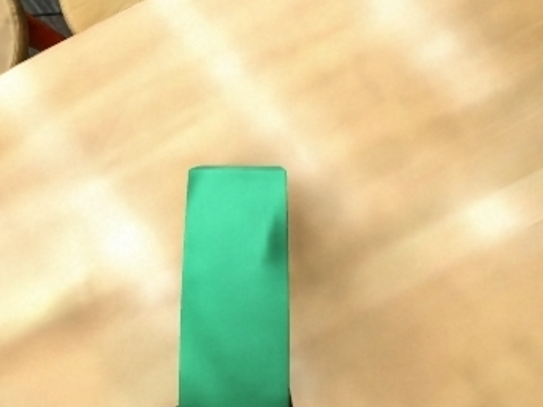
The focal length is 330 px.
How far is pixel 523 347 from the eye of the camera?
21.7 cm

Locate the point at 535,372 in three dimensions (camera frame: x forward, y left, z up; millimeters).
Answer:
(218, -150, -92)

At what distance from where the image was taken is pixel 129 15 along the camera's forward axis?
187 mm

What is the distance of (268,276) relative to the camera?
12.1 centimetres

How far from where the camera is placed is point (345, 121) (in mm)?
199

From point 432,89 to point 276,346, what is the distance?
17.2cm

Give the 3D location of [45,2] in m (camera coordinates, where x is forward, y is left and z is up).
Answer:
(1.057, 0.857, 0.766)

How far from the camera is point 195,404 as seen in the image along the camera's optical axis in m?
0.122

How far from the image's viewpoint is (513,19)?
19.4 centimetres

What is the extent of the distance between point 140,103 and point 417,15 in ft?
0.599

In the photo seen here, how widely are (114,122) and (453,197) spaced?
8.41 inches

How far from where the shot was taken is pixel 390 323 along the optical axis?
8.39 inches

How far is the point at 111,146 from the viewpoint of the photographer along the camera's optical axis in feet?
0.644

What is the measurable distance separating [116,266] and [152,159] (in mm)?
70

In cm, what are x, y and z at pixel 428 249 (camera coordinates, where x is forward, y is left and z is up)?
(20.9, -9.2, -2.3)

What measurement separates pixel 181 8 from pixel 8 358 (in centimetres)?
24.4

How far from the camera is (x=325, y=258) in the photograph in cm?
20.8

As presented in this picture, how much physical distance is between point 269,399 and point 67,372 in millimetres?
157
